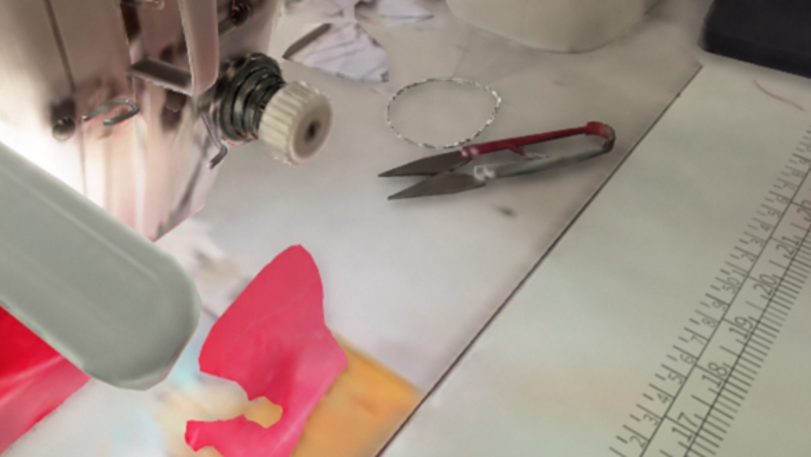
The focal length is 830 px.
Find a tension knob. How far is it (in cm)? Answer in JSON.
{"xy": [282, 135], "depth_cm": 20.8}
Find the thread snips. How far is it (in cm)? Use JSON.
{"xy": [444, 180], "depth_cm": 36.3}
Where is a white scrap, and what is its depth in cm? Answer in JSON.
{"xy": [359, 60], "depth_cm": 44.4}
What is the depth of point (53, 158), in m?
0.19
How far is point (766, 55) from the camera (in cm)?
41.5
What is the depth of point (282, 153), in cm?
21.0
